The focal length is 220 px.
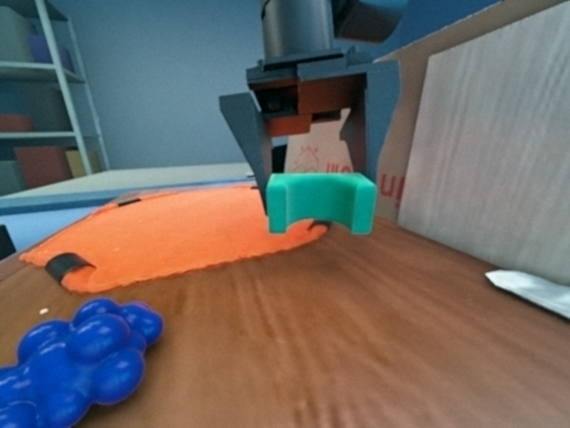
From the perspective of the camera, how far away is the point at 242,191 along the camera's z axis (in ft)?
1.362

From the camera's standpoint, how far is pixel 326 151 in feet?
1.173

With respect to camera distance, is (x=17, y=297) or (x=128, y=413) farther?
(x=17, y=297)

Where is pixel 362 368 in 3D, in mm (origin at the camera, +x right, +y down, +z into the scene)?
(30, 61, 88)

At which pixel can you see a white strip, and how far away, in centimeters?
[533, 286], 12.3 centimeters

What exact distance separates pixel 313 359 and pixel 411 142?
0.213 m

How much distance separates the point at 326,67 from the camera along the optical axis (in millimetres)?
135

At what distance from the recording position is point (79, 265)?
0.511 feet

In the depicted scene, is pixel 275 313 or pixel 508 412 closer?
pixel 508 412

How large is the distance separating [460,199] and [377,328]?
131mm

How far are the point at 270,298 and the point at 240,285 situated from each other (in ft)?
0.077

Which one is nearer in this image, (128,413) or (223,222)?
(128,413)

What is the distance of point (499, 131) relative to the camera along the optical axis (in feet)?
0.490

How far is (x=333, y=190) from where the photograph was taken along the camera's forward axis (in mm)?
142

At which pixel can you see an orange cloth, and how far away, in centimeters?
[175,234], 22.2 centimeters

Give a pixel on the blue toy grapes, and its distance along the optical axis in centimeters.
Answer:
[82, 377], 7.2 centimeters

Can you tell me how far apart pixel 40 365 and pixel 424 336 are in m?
0.144

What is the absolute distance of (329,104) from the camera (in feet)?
0.563

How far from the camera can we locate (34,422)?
2.52 inches

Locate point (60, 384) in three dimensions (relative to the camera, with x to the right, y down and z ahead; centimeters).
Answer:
(-7.0, 5.3, 6.9)
